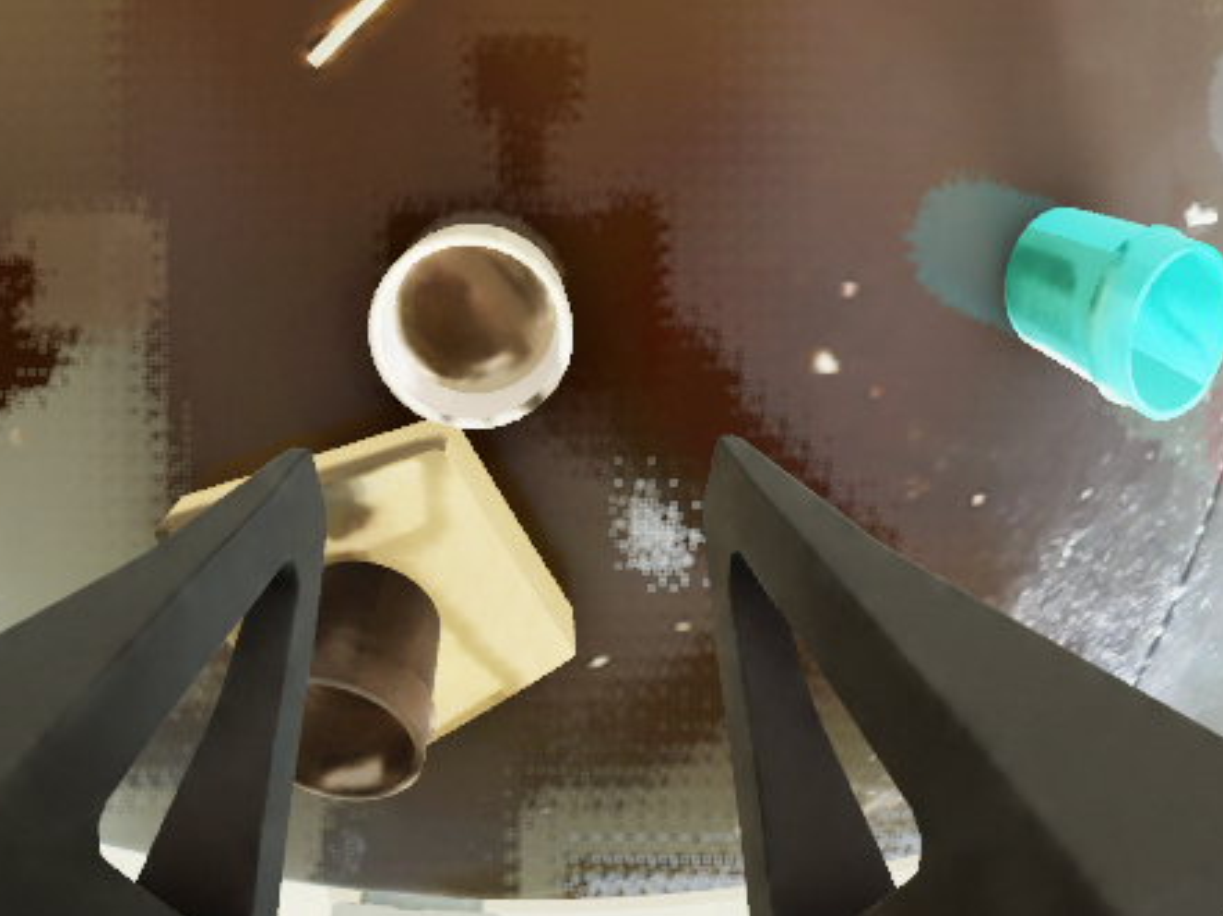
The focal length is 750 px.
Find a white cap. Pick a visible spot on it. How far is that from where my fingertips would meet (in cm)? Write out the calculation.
Where the fingertips would meet: at (510, 483), depth ≈ 9.7 cm
White cap: at (441, 355), depth ≈ 14.1 cm
Forward = object depth - fingertip depth = 14.1 - 9.7 = 4.4 cm
Right of the fingertips ≈ -1.4 cm
Down from the fingertips ≈ -1.7 cm
Distance = √(forward² + right² + down²) = √(4.4² + (-1.4)² + (-1.7)²) = 4.9 cm
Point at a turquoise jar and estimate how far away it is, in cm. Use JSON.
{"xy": [1171, 303], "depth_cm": 11.4}
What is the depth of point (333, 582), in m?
0.13
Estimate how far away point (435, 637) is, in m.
0.14
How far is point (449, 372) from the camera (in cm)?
14.2
